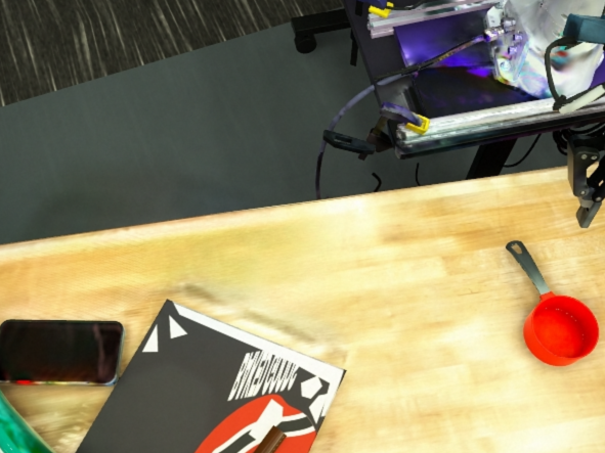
The red scoop at (562, 338) sits 0.7 m from the camera.
Measured point to point, point (170, 191) and the red scoop at (562, 338) are 1.4 m apart.
Point (497, 16) lies at roughly 1.2 m from the camera.
The estimated distance from point (221, 216) to point (171, 16) is 1.6 m.
The distance from the camera to point (78, 204) comes out to 1.9 m.
Between point (221, 216) and point (519, 167), the one lying at greater depth is point (519, 167).
Seen from the camera, point (120, 276) lies at a depth of 0.8 m.
